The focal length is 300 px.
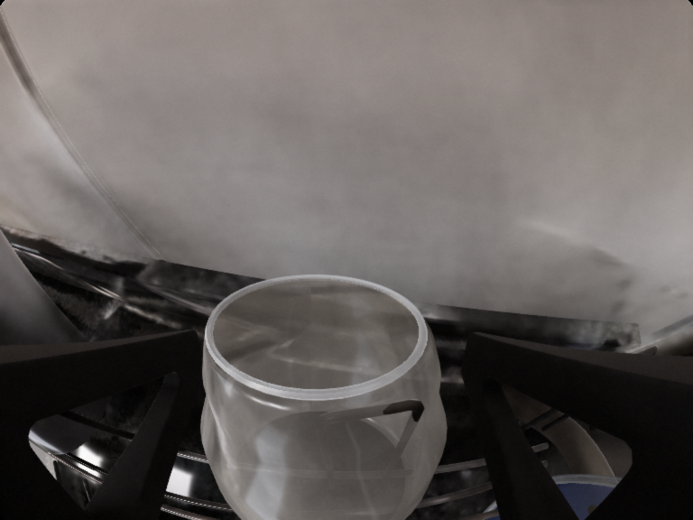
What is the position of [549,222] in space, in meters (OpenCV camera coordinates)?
(0.063, -0.012, 0.076)

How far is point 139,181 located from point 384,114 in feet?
0.288

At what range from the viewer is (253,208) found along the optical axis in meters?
0.094

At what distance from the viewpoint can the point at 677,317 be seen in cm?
12.4

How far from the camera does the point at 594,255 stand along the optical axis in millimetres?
85

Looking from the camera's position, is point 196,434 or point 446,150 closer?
point 446,150

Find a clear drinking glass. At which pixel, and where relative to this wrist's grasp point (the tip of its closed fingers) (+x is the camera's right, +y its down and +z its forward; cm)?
[339,372], offset (0.3, -0.5, -2.4)

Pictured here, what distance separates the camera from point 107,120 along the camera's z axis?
60mm

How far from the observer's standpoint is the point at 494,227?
0.083 meters

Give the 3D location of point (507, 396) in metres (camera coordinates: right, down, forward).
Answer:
(0.105, 0.089, 0.159)

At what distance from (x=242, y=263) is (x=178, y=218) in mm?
38

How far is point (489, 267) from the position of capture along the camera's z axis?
106mm

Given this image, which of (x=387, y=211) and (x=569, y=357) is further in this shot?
(x=387, y=211)

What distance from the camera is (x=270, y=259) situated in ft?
0.413

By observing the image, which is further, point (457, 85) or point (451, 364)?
point (451, 364)

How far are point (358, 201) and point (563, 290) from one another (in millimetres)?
107

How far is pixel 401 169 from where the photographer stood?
0.070 metres

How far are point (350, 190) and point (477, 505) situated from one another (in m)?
0.225
